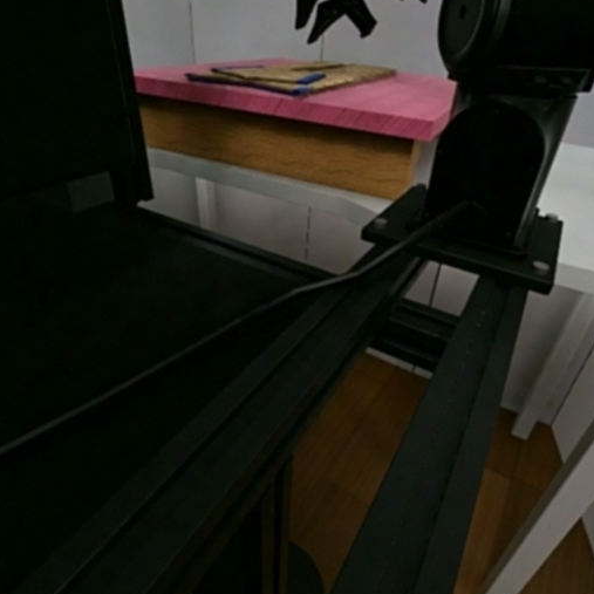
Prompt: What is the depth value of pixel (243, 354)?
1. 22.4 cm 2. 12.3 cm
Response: 1. 22.4 cm

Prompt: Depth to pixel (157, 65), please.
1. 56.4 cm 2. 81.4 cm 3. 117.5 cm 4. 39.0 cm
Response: 3. 117.5 cm

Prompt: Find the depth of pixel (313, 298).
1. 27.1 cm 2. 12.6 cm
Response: 1. 27.1 cm

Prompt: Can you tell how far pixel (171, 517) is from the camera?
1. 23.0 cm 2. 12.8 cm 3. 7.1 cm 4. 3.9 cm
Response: 2. 12.8 cm

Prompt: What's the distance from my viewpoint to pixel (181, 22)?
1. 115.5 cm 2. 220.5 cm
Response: 1. 115.5 cm

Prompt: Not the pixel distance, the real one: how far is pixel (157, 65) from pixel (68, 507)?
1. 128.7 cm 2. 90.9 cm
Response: 1. 128.7 cm

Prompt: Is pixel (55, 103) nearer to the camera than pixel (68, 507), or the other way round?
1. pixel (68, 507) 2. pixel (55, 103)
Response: 1. pixel (68, 507)

